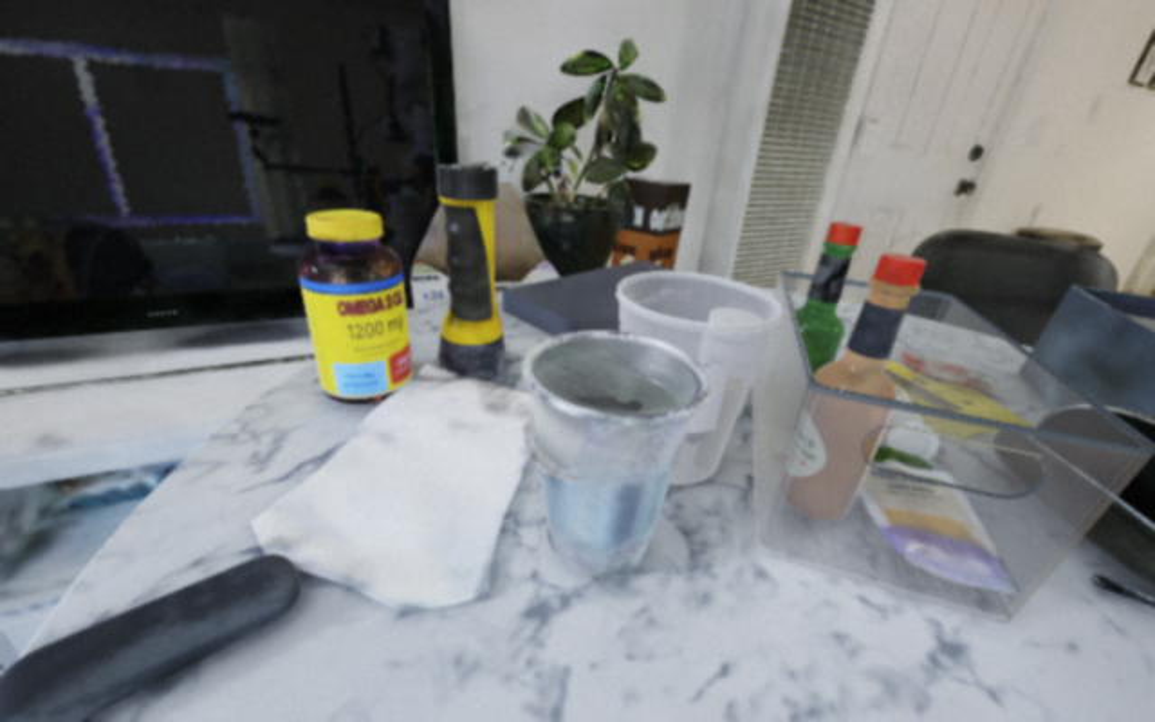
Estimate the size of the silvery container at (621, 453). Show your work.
Actual size ≈ 13.4 cm
Edge pixels: (548, 536), (634, 334)
Size in the image = √((634 − 548)² + (536 − 334)²) = 220 px
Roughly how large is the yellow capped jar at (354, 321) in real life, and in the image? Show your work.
Actual size ≈ 14.0 cm
Edge pixels: (347, 241), (363, 404)
Size in the image = √((363 − 347)² + (404 − 241)²) = 164 px
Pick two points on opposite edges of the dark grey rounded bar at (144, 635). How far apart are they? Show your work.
Actual size ≈ 3.6 cm
Edge pixels: (133, 608), (163, 678)
Size in the image = √((163 − 133)² + (678 − 608)²) = 76 px
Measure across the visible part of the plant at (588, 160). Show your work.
Actual size ≈ 25.0 cm
Edge pixels: (521, 180), (651, 142)
Size in the image = √((651 − 521)² + (180 − 142)²) = 135 px
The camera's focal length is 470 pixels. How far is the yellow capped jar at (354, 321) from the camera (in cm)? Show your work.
Depth = focal length × actual size ÷ size in the image = 470 × 14.0 ÷ 164 = 40.1 cm
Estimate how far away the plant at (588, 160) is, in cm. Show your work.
Depth = focal length × actual size ÷ size in the image = 470 × 25.0 ÷ 135 = 87.0 cm
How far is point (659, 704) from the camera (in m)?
0.221
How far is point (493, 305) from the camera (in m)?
0.460
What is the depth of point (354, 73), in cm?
75.1
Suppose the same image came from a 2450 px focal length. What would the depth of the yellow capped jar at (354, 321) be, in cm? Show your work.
Depth = focal length × actual size ÷ size in the image = 2450 × 14.0 ÷ 164 = 209.1 cm
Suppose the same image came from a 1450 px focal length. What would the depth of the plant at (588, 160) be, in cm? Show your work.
Depth = focal length × actual size ÷ size in the image = 1450 × 25.0 ÷ 135 = 268.5 cm
